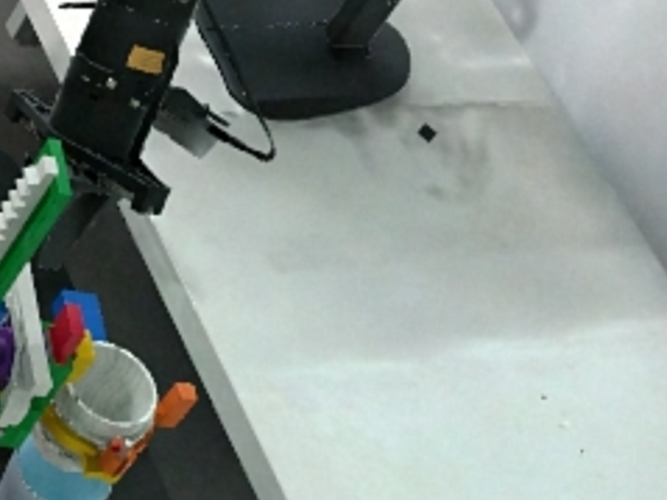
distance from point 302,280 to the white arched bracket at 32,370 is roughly 0.49 m
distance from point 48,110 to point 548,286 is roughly 0.75 m
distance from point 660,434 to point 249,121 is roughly 0.48 m
